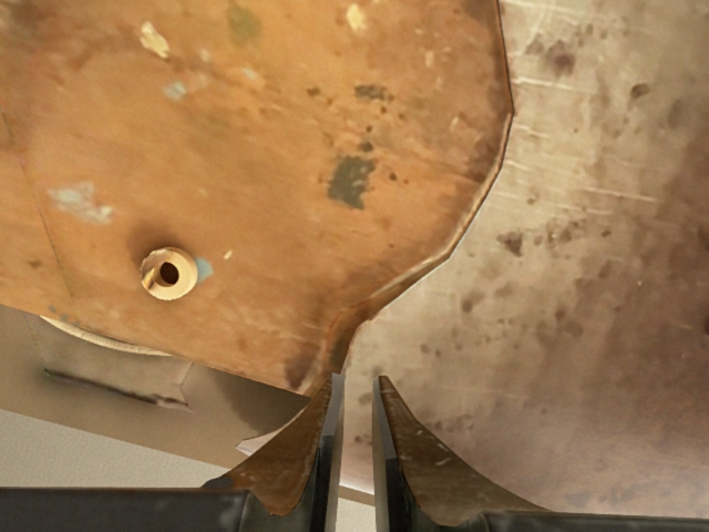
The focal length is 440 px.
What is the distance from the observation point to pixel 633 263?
25.3cm

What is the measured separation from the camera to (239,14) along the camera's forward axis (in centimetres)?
22.5

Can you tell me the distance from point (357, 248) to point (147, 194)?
0.385 feet

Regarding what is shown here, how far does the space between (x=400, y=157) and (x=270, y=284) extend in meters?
0.101

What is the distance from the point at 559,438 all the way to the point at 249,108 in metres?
0.261

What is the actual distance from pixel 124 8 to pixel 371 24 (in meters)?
0.126

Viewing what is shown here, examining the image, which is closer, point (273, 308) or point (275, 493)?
point (275, 493)

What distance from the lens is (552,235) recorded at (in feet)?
0.816

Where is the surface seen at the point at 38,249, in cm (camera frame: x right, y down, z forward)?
(-17.3, -0.9, 23.9)

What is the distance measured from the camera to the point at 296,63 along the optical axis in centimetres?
23.0

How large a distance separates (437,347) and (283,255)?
101 millimetres

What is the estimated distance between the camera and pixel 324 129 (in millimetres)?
236

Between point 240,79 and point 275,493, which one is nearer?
point 275,493

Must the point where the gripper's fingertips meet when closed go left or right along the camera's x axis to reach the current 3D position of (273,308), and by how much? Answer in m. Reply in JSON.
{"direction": "left", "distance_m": 0.047}

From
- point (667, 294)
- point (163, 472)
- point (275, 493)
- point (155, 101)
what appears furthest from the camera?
point (163, 472)

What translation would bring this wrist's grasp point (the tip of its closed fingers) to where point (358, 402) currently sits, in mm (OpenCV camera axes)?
(1, 46, 116)

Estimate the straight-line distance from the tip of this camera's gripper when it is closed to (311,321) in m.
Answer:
0.117

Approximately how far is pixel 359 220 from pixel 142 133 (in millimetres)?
124

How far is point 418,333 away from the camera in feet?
0.809

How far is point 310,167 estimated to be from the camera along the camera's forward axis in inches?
9.39

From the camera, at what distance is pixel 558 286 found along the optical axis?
253 mm

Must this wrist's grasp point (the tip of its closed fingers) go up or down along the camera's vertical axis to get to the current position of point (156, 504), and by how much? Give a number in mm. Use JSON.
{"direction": "up", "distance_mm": 17}

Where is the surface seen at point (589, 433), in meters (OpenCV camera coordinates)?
(0.142, 0.101, 0.264)

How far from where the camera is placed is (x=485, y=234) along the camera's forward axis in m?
0.247

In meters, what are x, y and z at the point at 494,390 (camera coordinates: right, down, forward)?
(0.081, 0.072, 0.254)

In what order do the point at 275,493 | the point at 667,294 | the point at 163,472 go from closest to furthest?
the point at 275,493 < the point at 667,294 < the point at 163,472
